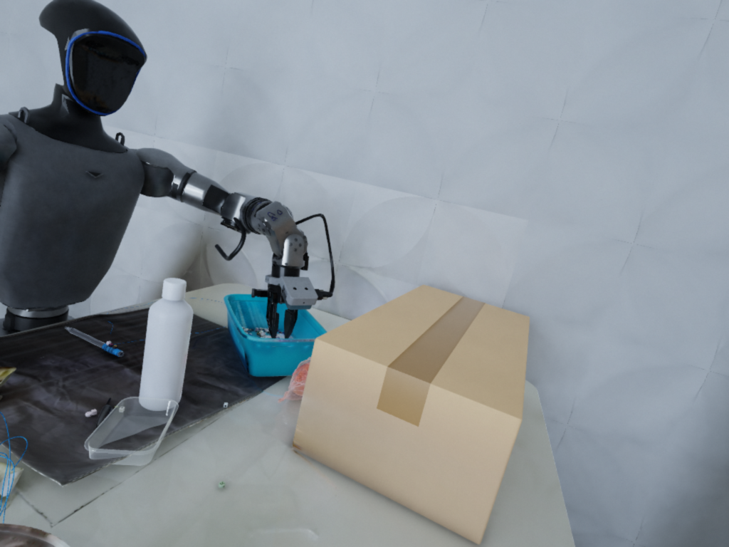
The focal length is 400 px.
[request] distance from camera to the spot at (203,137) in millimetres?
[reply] About 1063 mm from the camera.
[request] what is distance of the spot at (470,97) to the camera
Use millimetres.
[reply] Roughly 861 mm from the viewpoint.
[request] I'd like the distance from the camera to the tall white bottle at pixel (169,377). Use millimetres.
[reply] Maybe 485 mm.
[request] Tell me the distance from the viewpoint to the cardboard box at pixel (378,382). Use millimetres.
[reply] 432 mm from the camera.
